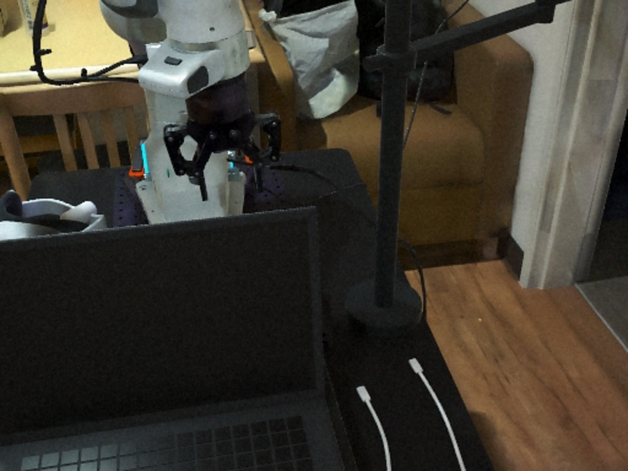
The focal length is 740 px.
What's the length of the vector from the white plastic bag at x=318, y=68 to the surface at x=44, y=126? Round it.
That's roughly 0.8 m.
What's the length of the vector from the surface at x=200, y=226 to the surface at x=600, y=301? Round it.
That's roughly 1.8 m.
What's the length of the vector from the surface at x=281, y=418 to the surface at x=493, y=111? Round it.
That's roughly 1.5 m.
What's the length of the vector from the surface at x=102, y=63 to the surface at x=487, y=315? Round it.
That's roughly 1.3 m.
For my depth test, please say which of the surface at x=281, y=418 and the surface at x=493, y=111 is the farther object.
I think the surface at x=493, y=111.
